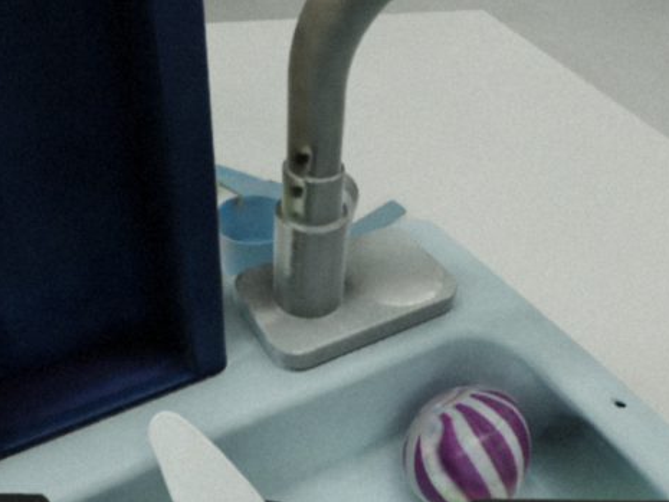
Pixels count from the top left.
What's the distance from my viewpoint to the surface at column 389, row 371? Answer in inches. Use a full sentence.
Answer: Seen from the camera, the surface at column 389, row 371 lies at a depth of 9.3 inches.
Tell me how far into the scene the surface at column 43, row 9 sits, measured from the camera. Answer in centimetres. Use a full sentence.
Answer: The estimated depth of the surface at column 43, row 9 from the camera is 15.1 centimetres.
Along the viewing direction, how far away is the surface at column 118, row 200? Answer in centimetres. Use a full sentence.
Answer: The distance from the camera to the surface at column 118, row 200 is 19.4 centimetres.
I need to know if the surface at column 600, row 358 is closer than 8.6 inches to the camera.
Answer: No.
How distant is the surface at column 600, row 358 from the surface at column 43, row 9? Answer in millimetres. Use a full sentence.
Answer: The actual distance between the surface at column 43, row 9 and the surface at column 600, row 358 is close to 361 millimetres.
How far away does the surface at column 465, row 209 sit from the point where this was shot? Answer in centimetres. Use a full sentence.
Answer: From the lens, the surface at column 465, row 209 is about 50.0 centimetres away.
